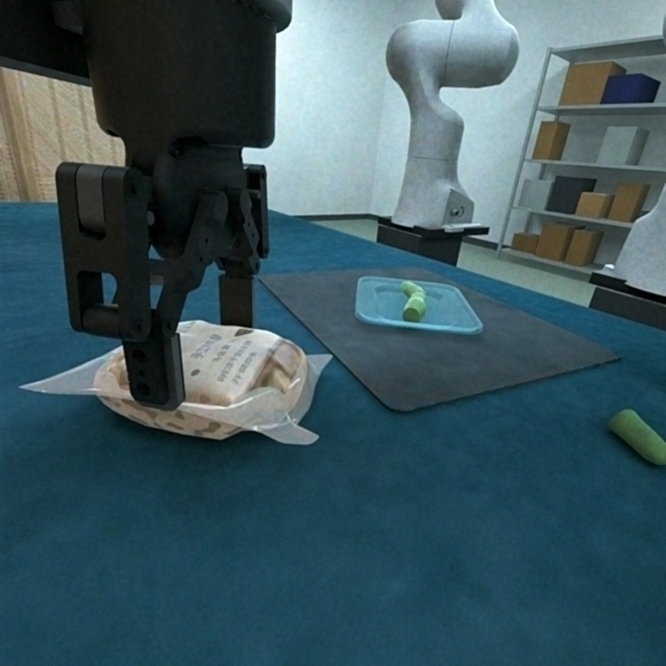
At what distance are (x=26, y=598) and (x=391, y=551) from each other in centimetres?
12.8

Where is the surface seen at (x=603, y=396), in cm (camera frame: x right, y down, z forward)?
(19.5, 4.6, 28.7)

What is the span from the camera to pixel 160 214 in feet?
0.52

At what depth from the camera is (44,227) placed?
62.8 cm

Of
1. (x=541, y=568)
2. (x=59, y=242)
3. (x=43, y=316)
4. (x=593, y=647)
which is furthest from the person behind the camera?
(x=59, y=242)

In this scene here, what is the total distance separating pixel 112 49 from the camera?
0.14 metres

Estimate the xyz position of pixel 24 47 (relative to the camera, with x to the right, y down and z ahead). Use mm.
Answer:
(-119, -110, 153)

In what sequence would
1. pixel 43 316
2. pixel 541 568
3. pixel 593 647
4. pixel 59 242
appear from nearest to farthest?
pixel 593 647 < pixel 541 568 < pixel 43 316 < pixel 59 242

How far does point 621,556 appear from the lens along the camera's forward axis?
0.545ft

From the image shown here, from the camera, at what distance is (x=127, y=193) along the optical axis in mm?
128

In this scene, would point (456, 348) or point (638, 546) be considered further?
point (456, 348)

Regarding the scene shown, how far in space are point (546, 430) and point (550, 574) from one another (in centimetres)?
10.4

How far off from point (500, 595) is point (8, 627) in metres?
0.17

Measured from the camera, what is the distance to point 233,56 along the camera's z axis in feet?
0.48

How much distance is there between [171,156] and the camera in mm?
152

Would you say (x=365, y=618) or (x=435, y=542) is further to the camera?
(x=435, y=542)

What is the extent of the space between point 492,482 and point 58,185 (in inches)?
8.65

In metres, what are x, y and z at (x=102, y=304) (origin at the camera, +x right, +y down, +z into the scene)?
(-0.085, -0.010, 0.146)

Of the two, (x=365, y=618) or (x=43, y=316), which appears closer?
(x=365, y=618)

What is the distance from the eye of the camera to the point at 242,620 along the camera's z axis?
0.13 meters

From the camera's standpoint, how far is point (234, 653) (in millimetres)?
123

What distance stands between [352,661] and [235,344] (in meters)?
0.15

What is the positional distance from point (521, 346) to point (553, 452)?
0.468ft
